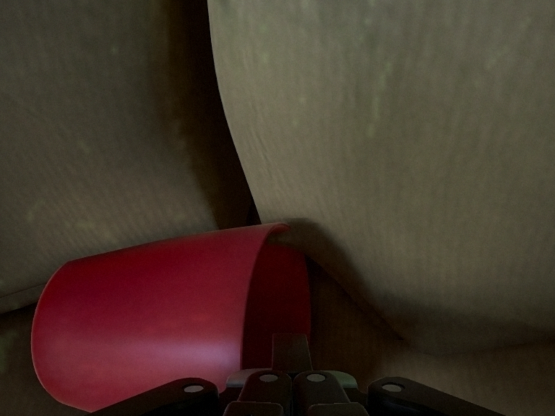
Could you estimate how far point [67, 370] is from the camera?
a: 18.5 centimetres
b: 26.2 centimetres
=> a
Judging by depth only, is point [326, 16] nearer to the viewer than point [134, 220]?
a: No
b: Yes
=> b
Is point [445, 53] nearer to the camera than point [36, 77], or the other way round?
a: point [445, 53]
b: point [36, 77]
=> a
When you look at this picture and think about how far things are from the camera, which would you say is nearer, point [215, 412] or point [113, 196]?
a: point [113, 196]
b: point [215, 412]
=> b
